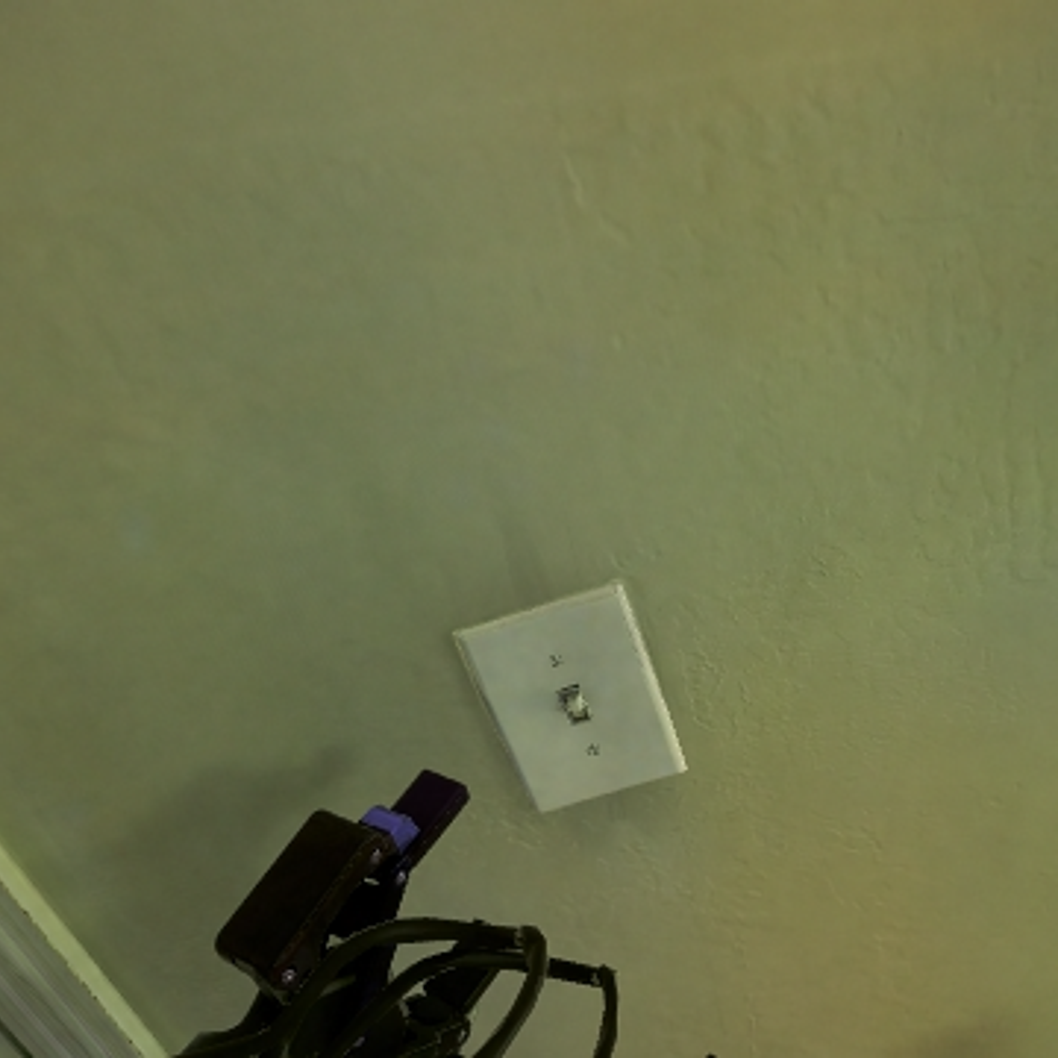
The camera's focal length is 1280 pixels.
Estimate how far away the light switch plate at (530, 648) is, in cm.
61.3
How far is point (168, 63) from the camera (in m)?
0.440
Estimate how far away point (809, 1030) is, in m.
0.775
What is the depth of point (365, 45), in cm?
44.3
